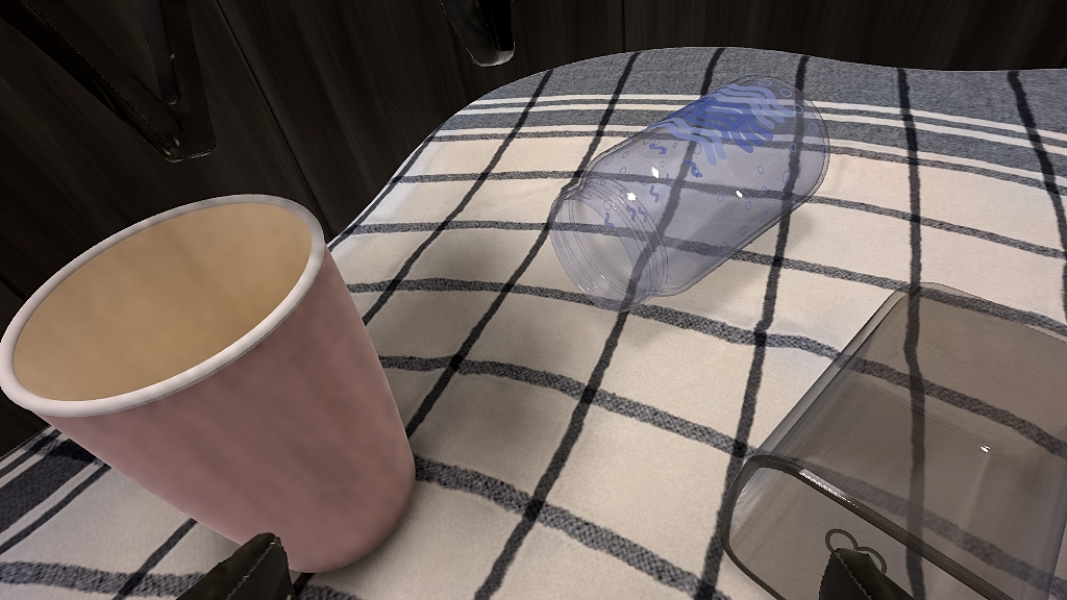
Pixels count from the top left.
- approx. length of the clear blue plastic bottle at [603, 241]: 13.0 cm
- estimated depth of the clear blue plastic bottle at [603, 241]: 27.3 cm
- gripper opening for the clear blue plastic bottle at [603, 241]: 6.6 cm
